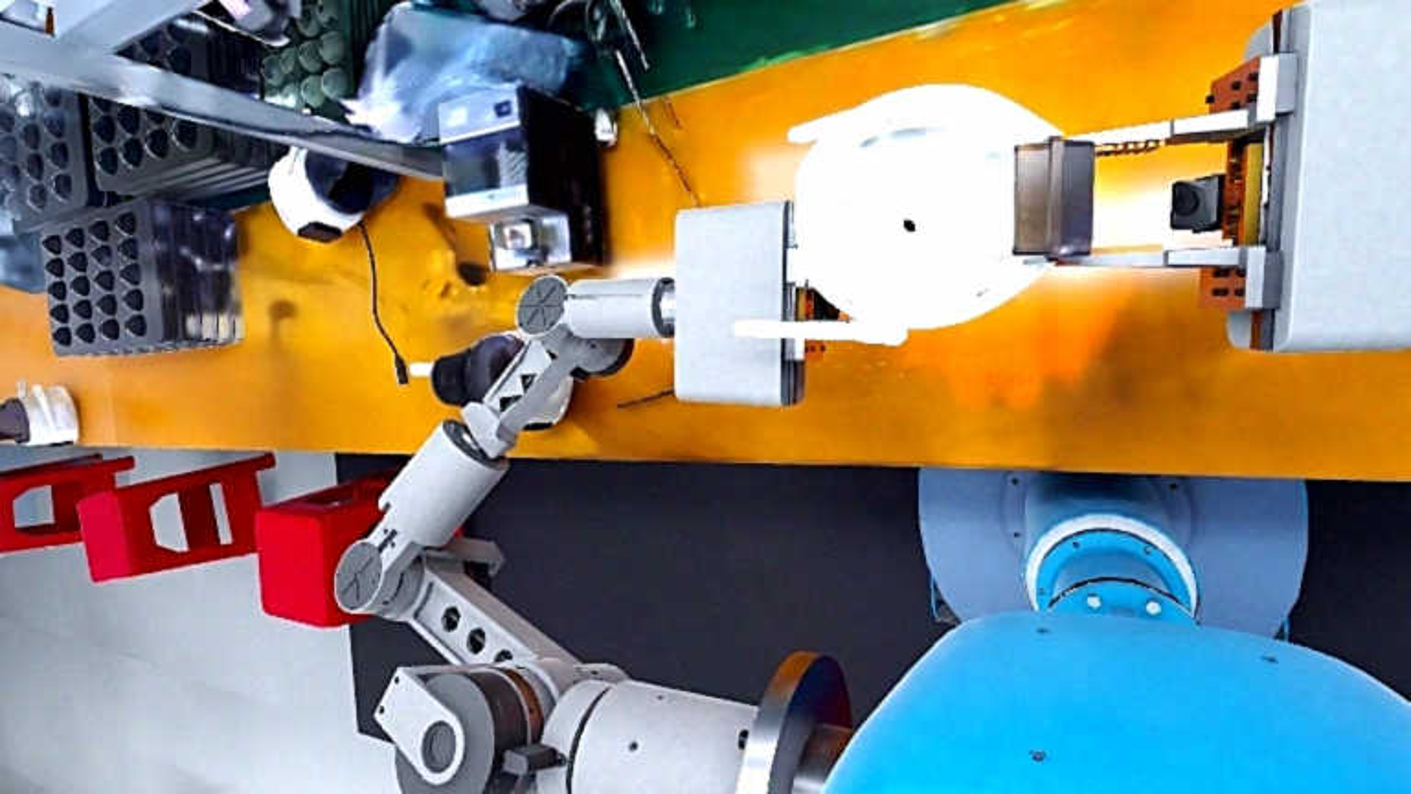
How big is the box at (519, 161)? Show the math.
True span ≈ 21.4 cm
Edge pixels: (514, 81), (528, 275)
Span in pixels = √((528 − 514)² + (275 − 81)²) = 195 px
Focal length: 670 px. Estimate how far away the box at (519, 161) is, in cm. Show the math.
Distance = focal length × true span / span in pixels = 670 × 21.4 / 195 = 73.5 cm
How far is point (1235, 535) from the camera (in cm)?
95.7
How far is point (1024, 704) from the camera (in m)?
0.32
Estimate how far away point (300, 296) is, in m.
1.13
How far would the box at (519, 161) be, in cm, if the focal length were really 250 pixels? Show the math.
Distance = focal length × true span / span in pixels = 250 × 21.4 / 195 = 27.4 cm
